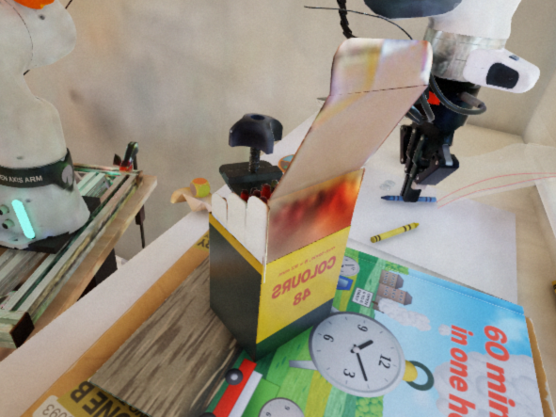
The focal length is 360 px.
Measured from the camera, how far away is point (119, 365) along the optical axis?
224 mm

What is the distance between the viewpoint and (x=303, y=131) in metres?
0.748

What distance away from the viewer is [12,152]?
0.583 meters

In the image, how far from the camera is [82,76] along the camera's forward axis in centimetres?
137.6

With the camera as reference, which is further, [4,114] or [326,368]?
[4,114]

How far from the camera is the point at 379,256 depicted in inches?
17.13

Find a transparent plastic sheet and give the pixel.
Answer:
(542, 160)

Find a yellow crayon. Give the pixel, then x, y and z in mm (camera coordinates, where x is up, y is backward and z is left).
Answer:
(389, 232), at (-31, -461, -143)

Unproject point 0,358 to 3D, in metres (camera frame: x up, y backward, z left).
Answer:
(-0.213, -0.524, 0.395)

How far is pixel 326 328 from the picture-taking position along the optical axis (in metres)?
0.262

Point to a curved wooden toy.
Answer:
(180,197)

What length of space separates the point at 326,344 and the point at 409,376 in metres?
0.056

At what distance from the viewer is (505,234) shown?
1.635 ft

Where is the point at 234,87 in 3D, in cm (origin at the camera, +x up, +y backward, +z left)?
(37.9, -113.1, 13.5)

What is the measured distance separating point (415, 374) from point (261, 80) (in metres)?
0.988

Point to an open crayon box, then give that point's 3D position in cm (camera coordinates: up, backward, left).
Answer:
[268, 304], at (-5.5, -20.9, 0.5)

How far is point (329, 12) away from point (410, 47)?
2.935 feet

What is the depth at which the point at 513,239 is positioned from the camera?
19.32 inches

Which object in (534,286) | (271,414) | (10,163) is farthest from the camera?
(10,163)

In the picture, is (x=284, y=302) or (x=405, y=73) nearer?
(x=405, y=73)

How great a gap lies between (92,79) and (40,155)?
905 millimetres
